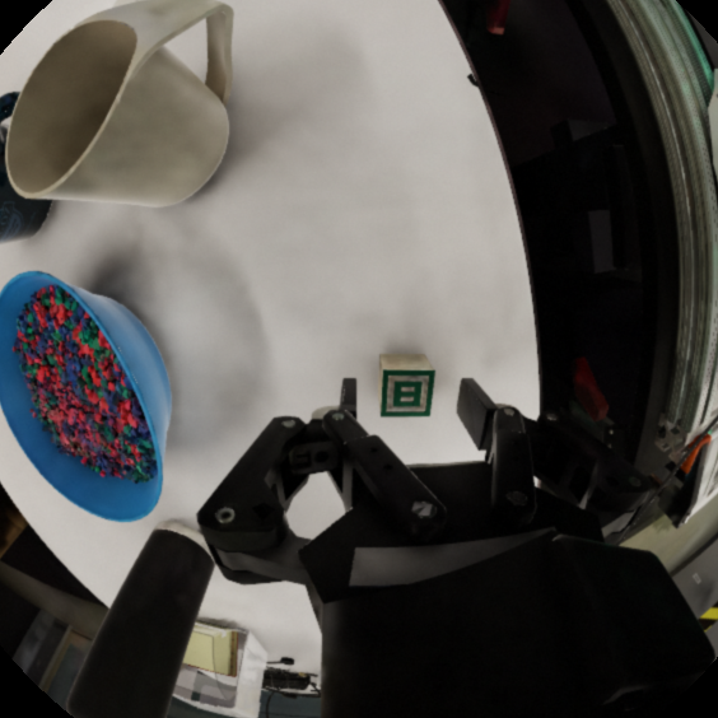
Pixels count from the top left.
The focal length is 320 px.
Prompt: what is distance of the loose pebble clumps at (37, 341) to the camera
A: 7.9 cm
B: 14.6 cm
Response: B

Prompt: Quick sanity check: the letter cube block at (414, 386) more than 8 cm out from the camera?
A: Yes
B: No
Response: A

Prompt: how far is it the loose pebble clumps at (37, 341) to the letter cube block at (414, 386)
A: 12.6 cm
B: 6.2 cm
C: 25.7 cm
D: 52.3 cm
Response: C

